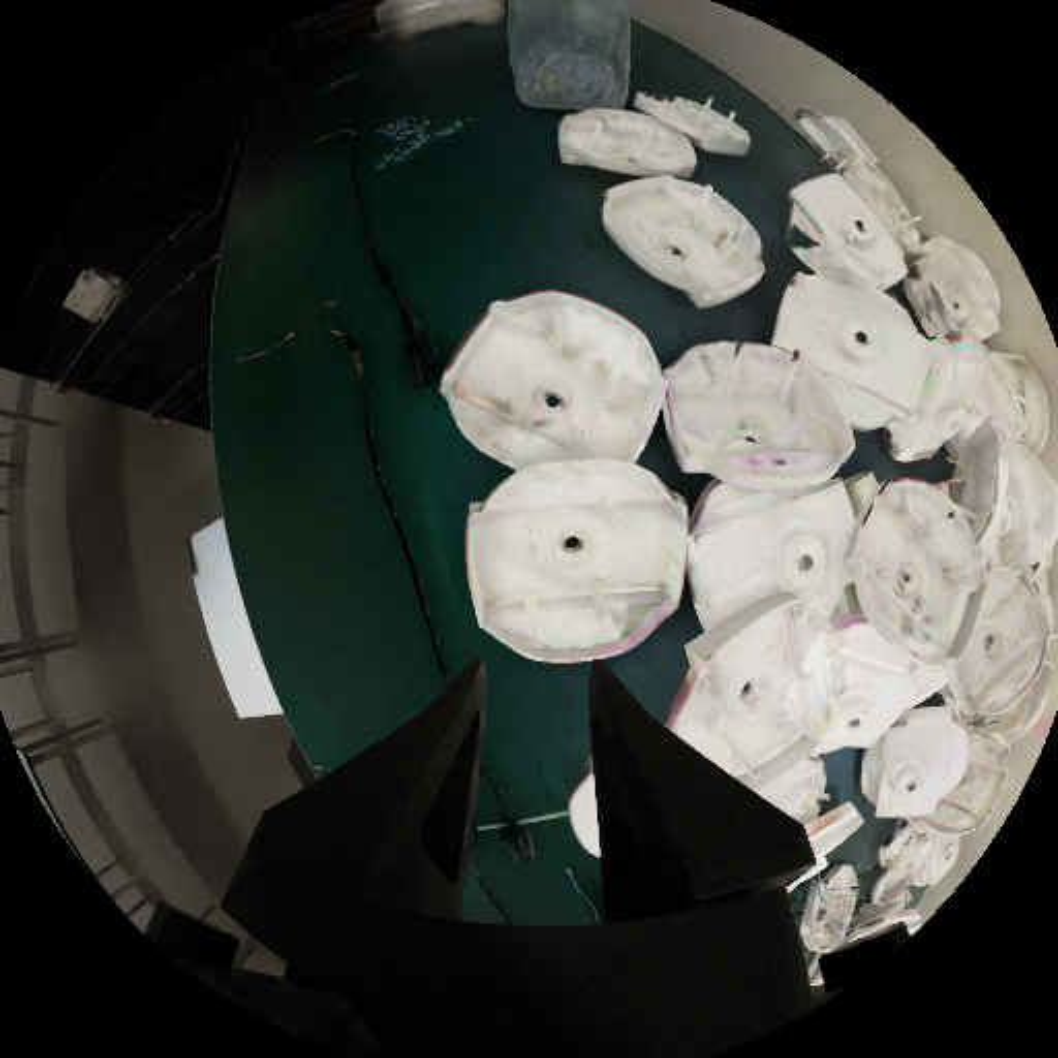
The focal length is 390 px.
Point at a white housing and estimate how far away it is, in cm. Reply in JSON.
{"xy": [620, 608], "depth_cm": 19.7}
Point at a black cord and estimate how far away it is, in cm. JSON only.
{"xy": [397, 527], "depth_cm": 21.7}
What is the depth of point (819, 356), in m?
0.17
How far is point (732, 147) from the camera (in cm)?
18.2
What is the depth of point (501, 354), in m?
0.20
